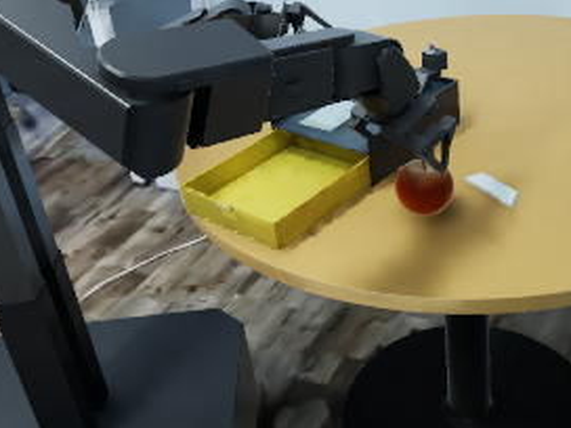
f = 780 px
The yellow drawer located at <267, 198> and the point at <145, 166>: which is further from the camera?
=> The yellow drawer located at <267, 198>
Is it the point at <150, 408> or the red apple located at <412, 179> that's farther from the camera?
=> The point at <150, 408>
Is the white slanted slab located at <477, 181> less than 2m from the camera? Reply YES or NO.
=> YES
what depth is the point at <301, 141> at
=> Around 1.29m
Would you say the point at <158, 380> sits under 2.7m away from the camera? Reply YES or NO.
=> YES
